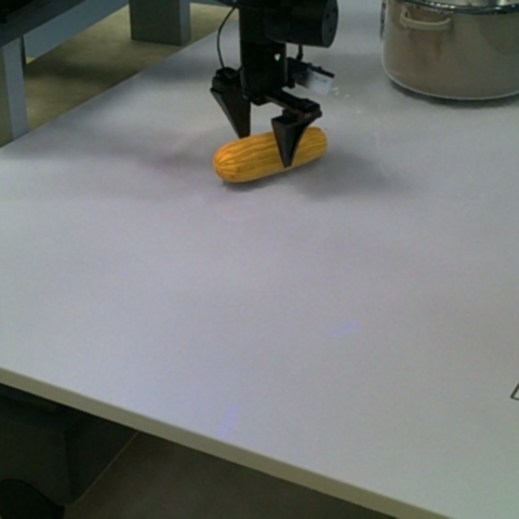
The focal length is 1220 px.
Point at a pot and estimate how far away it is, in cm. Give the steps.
Location: (407, 35)
Edge pixels: (465, 12), (465, 99)
Size in pixels = 99 − 12 = 87 px
Real size ≈ 12.7 cm
Depth = focal length × real size ÷ size in pixels = 1220 × 12.7 ÷ 87 = 178.1 cm
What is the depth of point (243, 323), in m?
1.247
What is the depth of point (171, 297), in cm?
129.7
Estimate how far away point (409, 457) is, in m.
1.047
